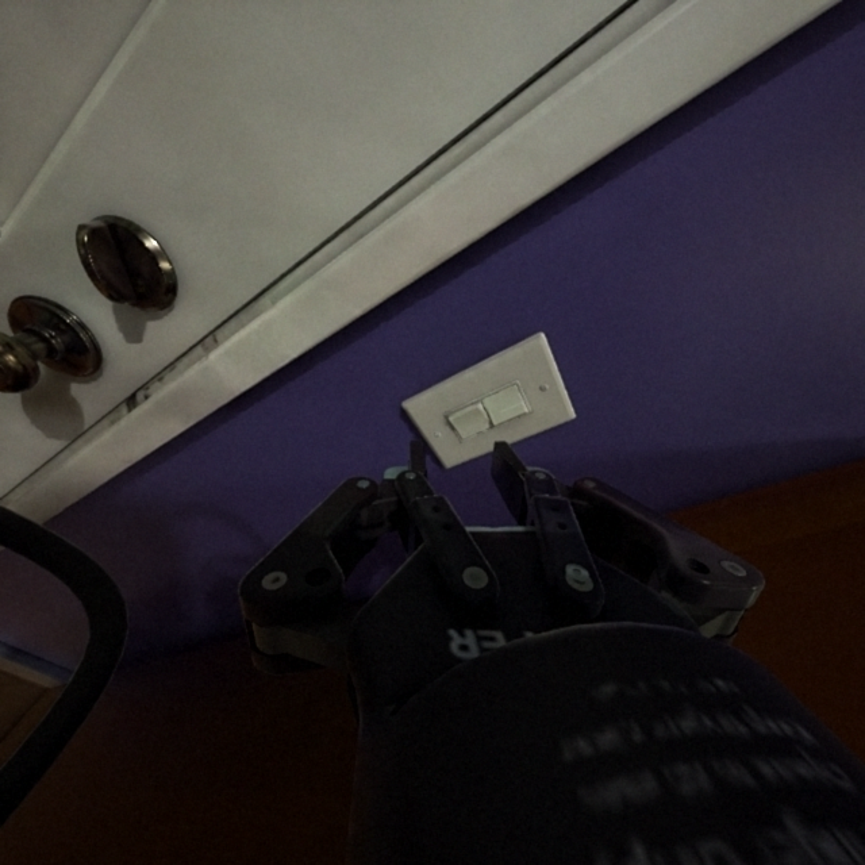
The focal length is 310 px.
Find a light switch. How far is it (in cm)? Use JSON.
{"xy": [538, 384], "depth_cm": 24.7}
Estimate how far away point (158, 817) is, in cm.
34.3
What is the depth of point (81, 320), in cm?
25.6
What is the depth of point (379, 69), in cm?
16.7
